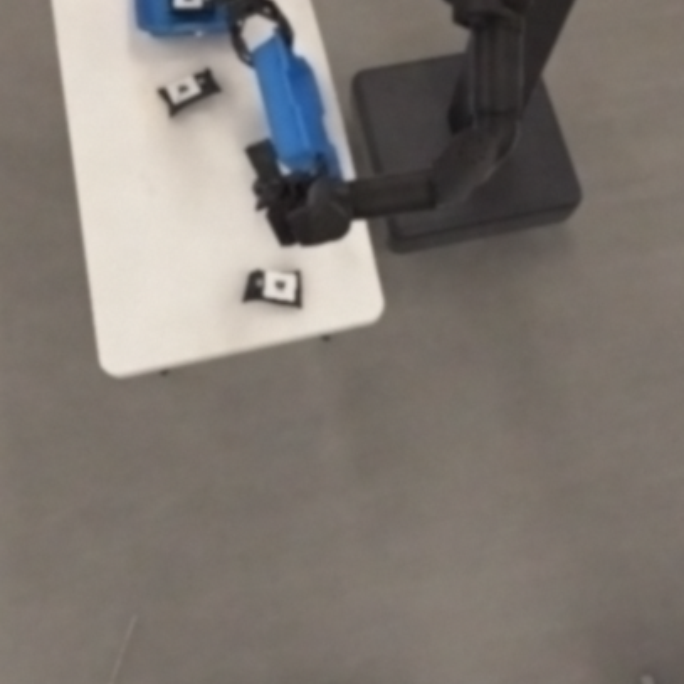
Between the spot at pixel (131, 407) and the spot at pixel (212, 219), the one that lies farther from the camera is the spot at pixel (131, 407).
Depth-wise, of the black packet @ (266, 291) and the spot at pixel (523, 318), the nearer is the black packet @ (266, 291).
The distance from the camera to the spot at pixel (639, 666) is 7.8 feet.
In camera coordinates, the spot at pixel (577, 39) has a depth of 9.3 feet.
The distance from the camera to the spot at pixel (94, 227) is 5.9 feet.
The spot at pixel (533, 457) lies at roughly 8.2 feet from the camera.
